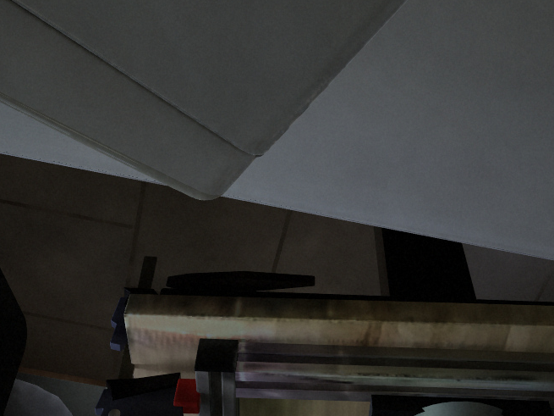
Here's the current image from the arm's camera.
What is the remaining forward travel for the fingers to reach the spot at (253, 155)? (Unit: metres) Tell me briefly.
Around 0.088 meters forward.
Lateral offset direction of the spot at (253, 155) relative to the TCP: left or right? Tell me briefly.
It's left for the spot at (253, 155).
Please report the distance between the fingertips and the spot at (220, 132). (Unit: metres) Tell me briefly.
0.110 meters.
